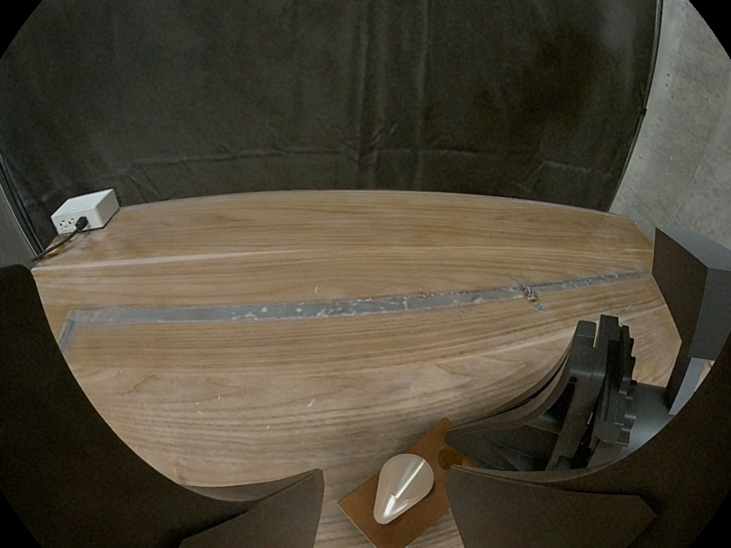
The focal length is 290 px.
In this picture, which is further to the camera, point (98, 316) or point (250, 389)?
point (98, 316)

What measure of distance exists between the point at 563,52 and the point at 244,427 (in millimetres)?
770

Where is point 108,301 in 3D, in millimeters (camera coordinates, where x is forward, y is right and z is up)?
(270, -327, -35)

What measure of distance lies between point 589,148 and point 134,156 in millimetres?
987

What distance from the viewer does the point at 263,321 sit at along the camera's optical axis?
0.286 meters

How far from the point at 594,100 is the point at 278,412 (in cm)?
82.2

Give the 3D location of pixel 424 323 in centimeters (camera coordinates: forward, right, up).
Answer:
(30.4, 6.3, -5.3)

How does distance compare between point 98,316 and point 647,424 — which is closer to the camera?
point 647,424

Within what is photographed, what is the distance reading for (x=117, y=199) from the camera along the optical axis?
418mm

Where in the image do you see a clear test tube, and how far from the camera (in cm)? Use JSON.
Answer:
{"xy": [399, 479], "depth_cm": 9.7}

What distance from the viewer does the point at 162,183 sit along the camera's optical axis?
417 millimetres

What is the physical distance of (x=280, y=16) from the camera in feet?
0.952

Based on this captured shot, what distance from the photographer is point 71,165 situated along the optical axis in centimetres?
32.8

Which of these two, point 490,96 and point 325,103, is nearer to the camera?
point 325,103

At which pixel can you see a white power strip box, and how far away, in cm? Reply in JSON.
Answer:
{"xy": [100, 210], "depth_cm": 35.4}

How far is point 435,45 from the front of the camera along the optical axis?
34.8 centimetres

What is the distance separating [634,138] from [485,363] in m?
0.834

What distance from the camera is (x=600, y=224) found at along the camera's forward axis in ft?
1.847

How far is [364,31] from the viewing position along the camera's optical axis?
32.3 centimetres
